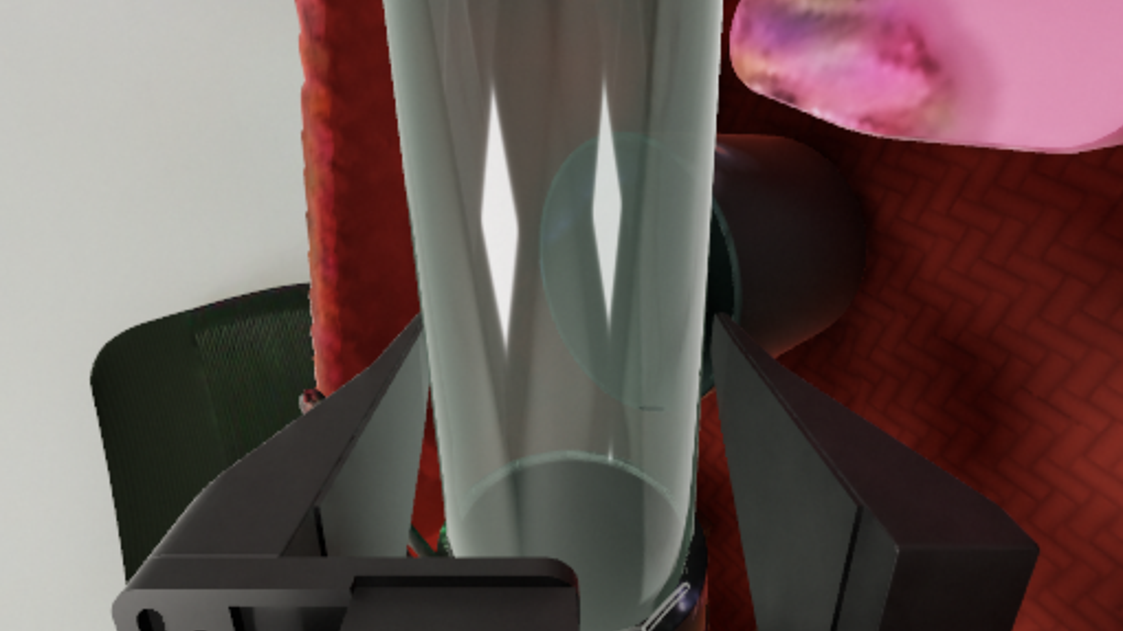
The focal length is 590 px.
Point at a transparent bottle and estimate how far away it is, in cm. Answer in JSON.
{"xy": [579, 297], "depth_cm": 11.9}
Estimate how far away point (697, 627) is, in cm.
16.7
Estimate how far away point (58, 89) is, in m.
0.982
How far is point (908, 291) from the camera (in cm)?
20.5
